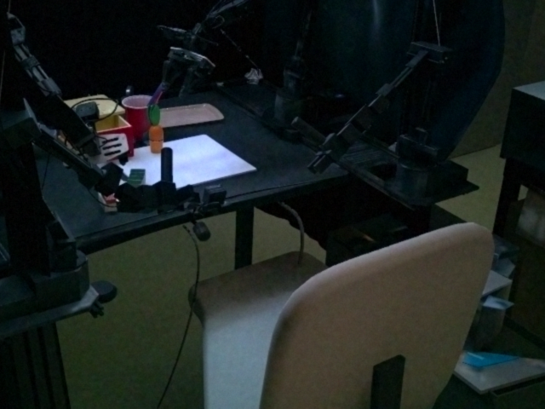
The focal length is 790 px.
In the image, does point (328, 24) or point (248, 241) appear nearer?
point (328, 24)

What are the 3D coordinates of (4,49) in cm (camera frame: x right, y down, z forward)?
(-44.8, -25.9, 131.2)

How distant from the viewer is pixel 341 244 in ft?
7.276

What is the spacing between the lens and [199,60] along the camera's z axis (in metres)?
2.043

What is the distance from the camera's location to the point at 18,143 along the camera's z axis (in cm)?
131.1

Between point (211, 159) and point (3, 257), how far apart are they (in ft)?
2.207

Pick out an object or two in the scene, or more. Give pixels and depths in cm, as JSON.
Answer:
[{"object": "toy carrot", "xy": [155, 135], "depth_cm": 213.9}]

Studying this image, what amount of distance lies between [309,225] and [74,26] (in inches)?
41.36

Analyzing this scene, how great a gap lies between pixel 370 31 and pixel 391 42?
173mm

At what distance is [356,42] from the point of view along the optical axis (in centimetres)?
239.2

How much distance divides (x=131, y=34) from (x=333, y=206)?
0.863 meters

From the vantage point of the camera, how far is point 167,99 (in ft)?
8.454

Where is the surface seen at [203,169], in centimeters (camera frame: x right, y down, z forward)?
(-18.5, -9.4, 209.3)

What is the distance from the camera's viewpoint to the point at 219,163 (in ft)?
6.995

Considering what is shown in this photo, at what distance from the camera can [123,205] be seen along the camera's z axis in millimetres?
1511

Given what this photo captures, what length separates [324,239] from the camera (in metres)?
2.735

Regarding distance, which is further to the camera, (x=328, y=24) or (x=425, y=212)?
(x=328, y=24)

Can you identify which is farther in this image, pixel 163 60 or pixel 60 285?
pixel 163 60
